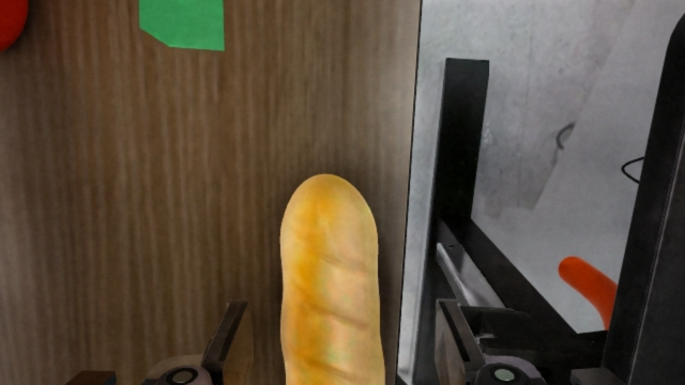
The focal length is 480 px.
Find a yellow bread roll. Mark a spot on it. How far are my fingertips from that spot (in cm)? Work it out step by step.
Where the fingertips would meet: at (342, 324), depth ≈ 15.8 cm
Yellow bread roll: at (319, 287), depth ≈ 13.4 cm
Forward = object depth − fingertip depth = 13.4 − 15.8 = -2.4 cm
Right of the fingertips ≈ -0.7 cm
Down from the fingertips ≈ -1.7 cm
Straight-line distance = √(forward² + right² + down²) = √((-2.4)² + (-0.7)² + (-1.7)²) = 3.0 cm
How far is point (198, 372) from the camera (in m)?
0.11
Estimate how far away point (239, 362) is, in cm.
13.4
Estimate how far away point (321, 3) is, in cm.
14.1
